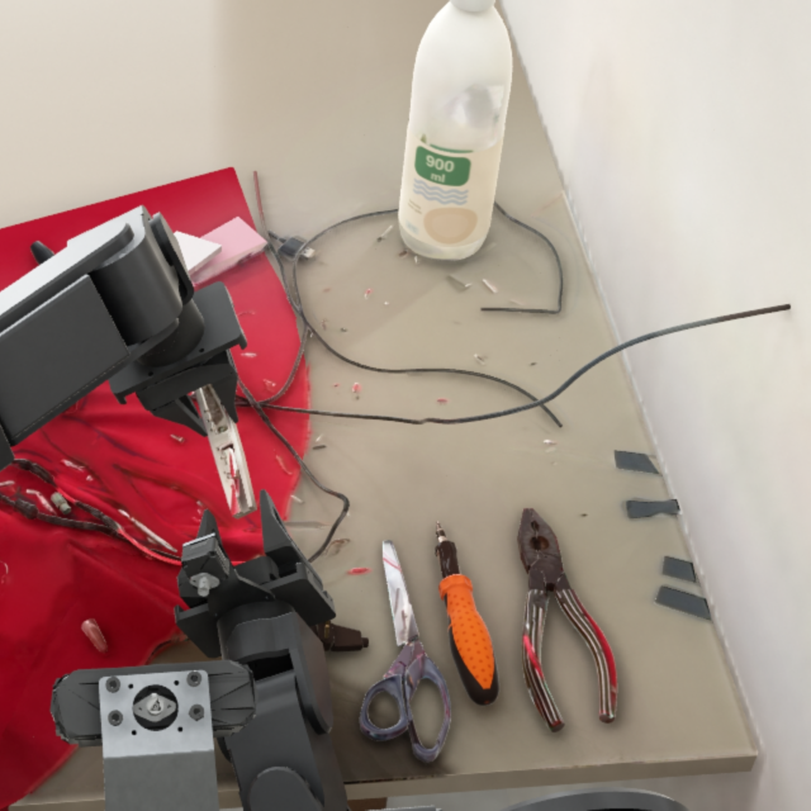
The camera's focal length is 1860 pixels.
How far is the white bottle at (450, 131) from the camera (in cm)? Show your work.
True span ≈ 8.5 cm
Opposite edges: (408, 126), (502, 138)
Span in pixels = √((502 - 408)² + (138 - 126)²) = 95 px
Depth = focal length · true span / span in pixels = 1860 · 8.5 / 95 = 166.4 cm
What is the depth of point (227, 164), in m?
1.865
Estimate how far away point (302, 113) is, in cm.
192.3
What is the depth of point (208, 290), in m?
1.350
